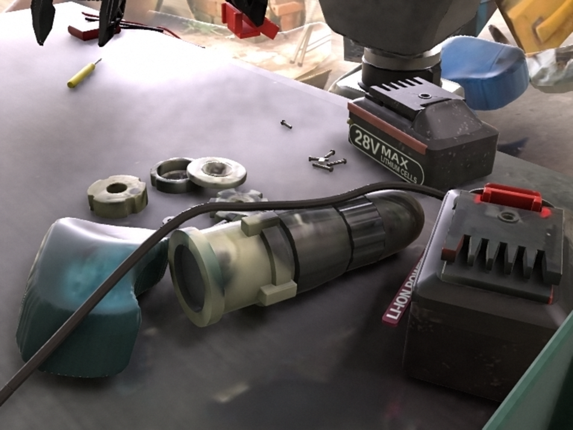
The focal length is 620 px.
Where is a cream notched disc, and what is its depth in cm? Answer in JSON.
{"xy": [101, 198], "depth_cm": 41.9}
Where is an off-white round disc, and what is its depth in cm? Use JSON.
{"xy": [218, 175], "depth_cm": 45.7}
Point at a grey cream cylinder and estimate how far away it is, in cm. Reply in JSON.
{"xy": [313, 257], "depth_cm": 32.6}
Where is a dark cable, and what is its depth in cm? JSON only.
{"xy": [98, 292], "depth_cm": 29.0}
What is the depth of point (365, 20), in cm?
62.3
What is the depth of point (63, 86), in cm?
63.8
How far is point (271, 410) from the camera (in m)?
0.284
